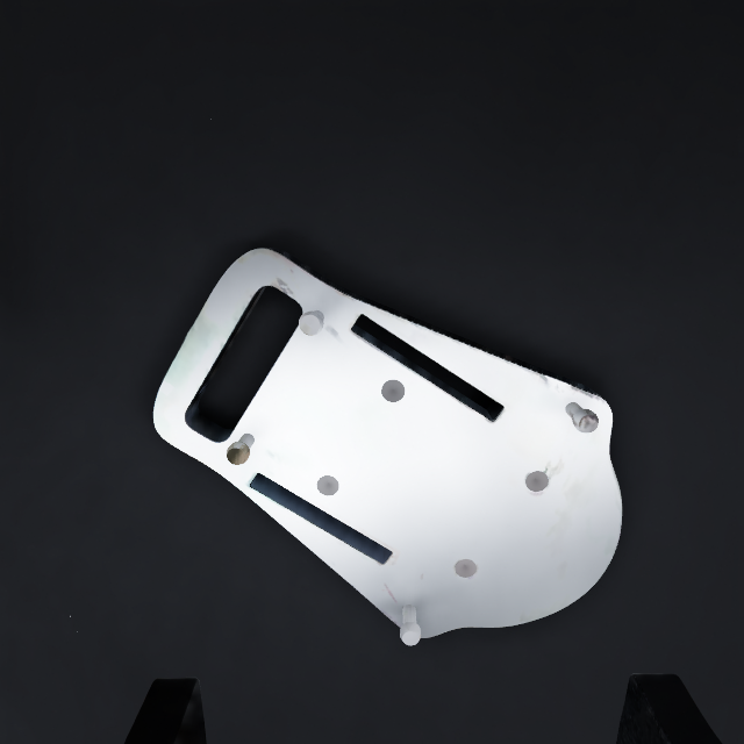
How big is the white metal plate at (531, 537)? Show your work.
Physical span ≈ 28.2 cm
Edges: (168, 368), (607, 564)
Apparent span = √((607 − 168)² + (564 − 368)²) = 481 px
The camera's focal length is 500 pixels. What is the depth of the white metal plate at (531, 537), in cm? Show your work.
Distance from the camera = focal length × physical span ÷ apparent span = 500 × 28.2 ÷ 481 = 29.3 cm
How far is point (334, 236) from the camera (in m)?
0.28
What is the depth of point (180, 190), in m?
0.28
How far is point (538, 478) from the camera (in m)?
0.29
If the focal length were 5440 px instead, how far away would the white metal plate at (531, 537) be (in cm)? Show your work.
Distance from the camera = focal length × physical span ÷ apparent span = 5440 × 28.2 ÷ 481 = 318.9 cm
